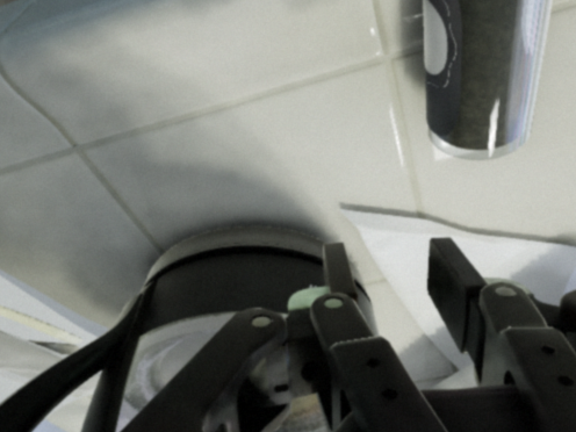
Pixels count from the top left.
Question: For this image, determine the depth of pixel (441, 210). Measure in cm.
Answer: 27.5 cm

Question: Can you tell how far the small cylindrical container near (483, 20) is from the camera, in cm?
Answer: 15.4 cm

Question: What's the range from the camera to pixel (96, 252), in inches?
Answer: 11.8 in

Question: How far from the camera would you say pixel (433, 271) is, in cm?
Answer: 16.1 cm

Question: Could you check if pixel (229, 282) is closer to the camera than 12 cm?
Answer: No

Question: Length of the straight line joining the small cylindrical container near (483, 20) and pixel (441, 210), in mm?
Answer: 137 mm

